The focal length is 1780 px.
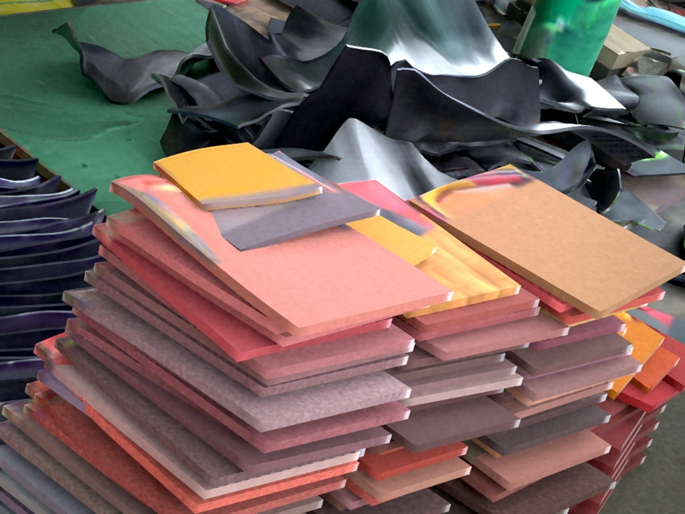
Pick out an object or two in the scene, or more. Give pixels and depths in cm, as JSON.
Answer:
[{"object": "light blue utility knife", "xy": [662, 16], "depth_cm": 132.9}, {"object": "curved dark grey strip", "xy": [408, 110], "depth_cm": 89.6}]

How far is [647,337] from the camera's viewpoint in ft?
2.694

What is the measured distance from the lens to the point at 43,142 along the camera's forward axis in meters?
0.894

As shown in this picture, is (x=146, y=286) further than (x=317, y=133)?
No

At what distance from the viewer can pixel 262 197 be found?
2.021ft

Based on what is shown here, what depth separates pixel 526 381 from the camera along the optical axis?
68.4 cm

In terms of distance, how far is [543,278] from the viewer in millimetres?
674

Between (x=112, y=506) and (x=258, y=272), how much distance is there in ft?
0.348

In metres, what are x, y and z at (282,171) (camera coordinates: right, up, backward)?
(-0.021, 0.030, -0.636)

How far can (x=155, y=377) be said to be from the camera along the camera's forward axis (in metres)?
0.610

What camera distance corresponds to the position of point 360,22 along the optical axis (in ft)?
3.139

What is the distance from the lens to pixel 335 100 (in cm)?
88.8

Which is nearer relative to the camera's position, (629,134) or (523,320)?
(523,320)

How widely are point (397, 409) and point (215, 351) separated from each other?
0.069m

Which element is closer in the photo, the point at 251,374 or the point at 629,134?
the point at 251,374

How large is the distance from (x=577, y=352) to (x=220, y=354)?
17.1cm

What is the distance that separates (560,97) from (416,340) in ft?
1.387

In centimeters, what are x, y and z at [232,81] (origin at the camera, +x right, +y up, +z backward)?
(-5.4, 8.6, -88.0)
